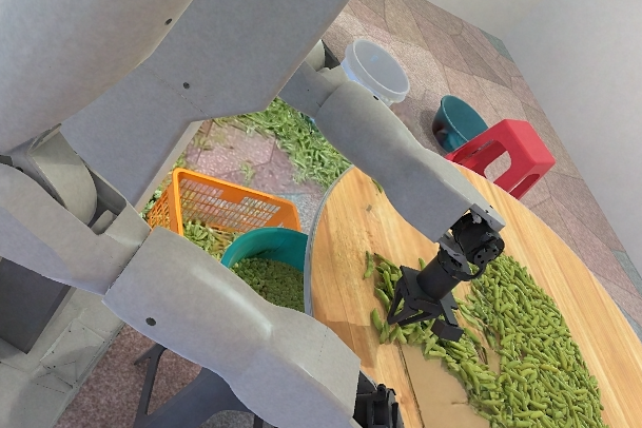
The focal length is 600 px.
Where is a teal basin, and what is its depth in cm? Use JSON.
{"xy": [266, 240], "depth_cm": 121.5}
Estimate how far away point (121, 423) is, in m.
1.48
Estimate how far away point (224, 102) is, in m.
0.68
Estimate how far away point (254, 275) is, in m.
1.21
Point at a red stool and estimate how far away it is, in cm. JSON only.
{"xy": [533, 163], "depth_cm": 277.5}
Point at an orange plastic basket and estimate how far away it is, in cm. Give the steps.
Location: (290, 220)
Opposite edges: (155, 202), (283, 198)
Apparent size = √((283 − 155)² + (202 − 198)²) = 128 px
Real size ≈ 40.4 cm
Distance from the camera = focal length × real size ÷ apparent size = 600 × 40.4 ÷ 128 = 189.4 cm
